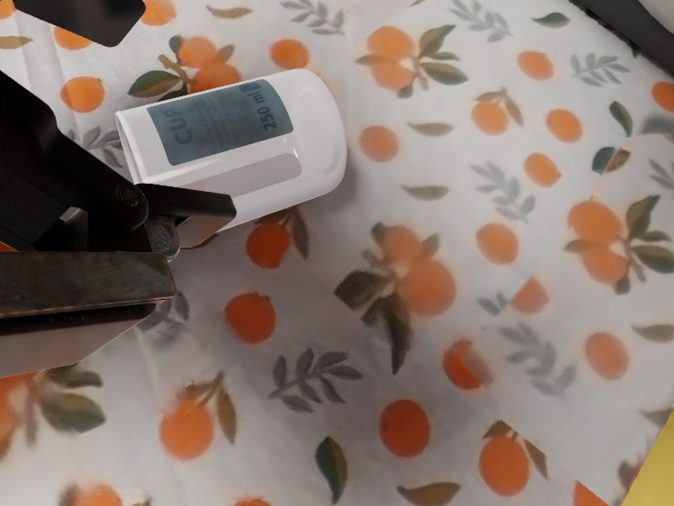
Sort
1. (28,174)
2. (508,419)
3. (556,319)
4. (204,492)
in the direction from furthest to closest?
(556,319) > (508,419) > (204,492) > (28,174)

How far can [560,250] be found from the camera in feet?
0.840

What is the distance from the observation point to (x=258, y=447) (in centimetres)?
18.5

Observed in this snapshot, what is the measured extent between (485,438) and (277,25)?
0.739 feet

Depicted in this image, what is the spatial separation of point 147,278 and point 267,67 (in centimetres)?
19.1

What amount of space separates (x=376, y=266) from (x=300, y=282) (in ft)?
0.121

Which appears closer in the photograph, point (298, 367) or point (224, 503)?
point (224, 503)

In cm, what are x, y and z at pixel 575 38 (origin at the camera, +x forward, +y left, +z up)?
(31.1, -13.7, 12.9)

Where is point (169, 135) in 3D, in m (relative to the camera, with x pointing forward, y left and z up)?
(0.156, 0.059, 0.041)

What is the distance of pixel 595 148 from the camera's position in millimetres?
285

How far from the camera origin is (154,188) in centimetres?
10.7

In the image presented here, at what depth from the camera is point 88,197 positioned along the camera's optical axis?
0.086 m

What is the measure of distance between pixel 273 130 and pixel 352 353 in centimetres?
10.0

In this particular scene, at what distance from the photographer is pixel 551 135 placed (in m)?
0.280

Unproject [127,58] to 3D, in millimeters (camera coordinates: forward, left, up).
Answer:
(223, 107, 99)

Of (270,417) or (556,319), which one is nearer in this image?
(270,417)

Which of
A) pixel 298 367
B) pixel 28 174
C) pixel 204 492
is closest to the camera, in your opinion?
pixel 28 174

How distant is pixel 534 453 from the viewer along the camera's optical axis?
0.716 ft

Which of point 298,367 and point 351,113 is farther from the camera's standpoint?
point 351,113

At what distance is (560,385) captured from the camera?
0.232 meters

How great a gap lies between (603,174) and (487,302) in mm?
105

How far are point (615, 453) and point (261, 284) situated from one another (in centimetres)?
16.5

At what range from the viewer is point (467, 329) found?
0.748ft
